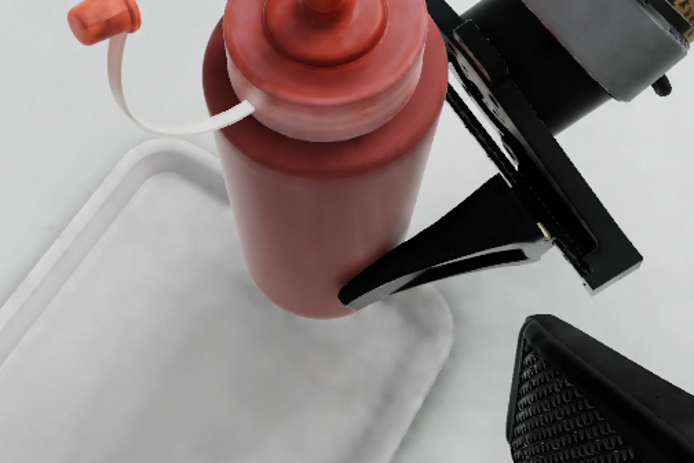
Question: Does the direction the gripper faces take it within 2 inches of the red sauce bottle at (298, 196)? (Y/N)
Answer: Y.

Question: How far does the hand have to reach forward to get level with the red sauce bottle at (298, 196)?
Answer: 4.3 inches.

